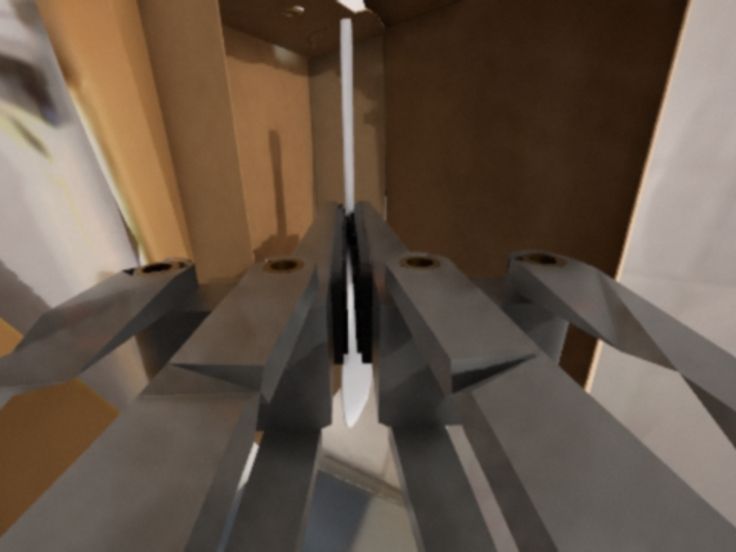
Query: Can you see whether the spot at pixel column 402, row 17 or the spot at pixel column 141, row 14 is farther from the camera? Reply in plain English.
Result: Comparing the spot at pixel column 141, row 14 and the spot at pixel column 402, row 17, the more distant object is the spot at pixel column 402, row 17.
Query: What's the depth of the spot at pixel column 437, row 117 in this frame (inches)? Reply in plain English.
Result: From the lens, the spot at pixel column 437, row 117 is about 6.7 inches away.
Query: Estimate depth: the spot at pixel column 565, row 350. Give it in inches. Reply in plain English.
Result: The spot at pixel column 565, row 350 has a depth from the camera of 6.3 inches.
